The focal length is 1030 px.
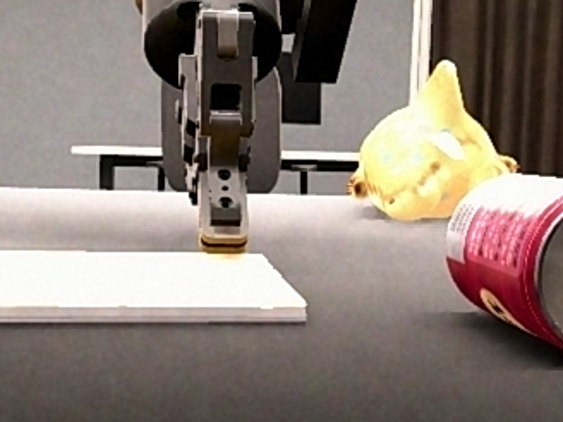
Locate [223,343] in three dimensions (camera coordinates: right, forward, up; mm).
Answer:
(-17, 315, -40)

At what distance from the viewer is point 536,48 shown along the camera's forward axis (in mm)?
1193

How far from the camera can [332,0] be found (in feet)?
1.846

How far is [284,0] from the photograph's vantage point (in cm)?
58.2

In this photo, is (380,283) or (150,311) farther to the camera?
(380,283)

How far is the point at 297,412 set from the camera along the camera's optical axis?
0.238 metres

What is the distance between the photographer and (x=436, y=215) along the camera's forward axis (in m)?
0.868

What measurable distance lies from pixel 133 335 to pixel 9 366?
5.4 centimetres

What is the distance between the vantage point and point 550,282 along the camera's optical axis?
0.965ft

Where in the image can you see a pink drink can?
[534,268]

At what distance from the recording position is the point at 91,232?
2.186 ft

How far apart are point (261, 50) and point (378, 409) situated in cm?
34.2

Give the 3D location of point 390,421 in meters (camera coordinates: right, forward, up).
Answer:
(0.025, 0.232, -0.047)

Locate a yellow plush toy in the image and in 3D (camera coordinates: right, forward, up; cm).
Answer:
(411,175), at (10.4, 82.2, 2.8)

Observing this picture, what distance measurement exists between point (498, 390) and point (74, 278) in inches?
7.72

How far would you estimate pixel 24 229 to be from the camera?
67.9 cm
